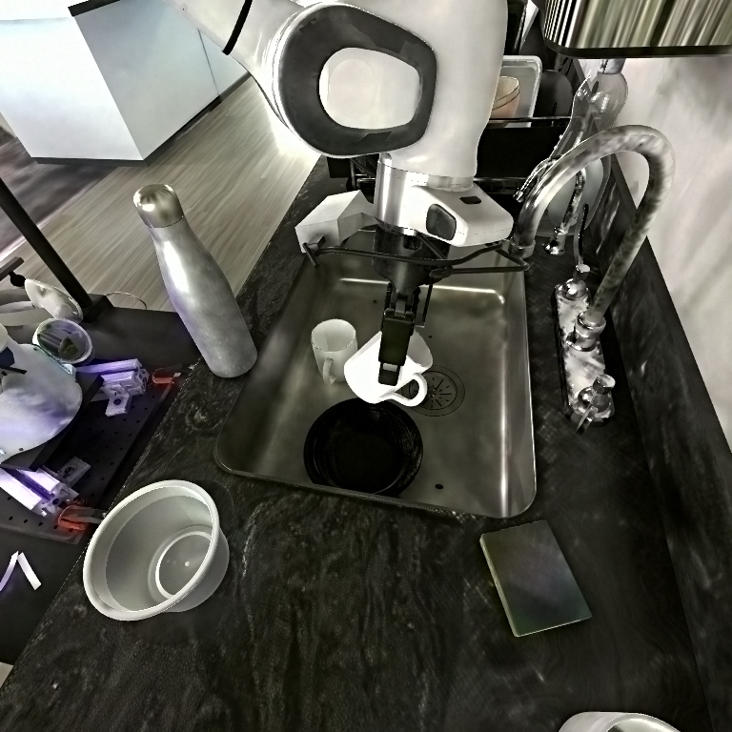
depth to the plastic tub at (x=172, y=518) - 43.0 centimetres
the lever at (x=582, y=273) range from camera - 57.1 centimetres
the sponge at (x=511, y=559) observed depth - 38.4 centimetres
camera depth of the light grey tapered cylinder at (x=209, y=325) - 49.0 centimetres
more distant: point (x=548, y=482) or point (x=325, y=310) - point (x=325, y=310)
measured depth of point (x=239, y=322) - 52.5 centimetres
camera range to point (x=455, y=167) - 32.7 centimetres
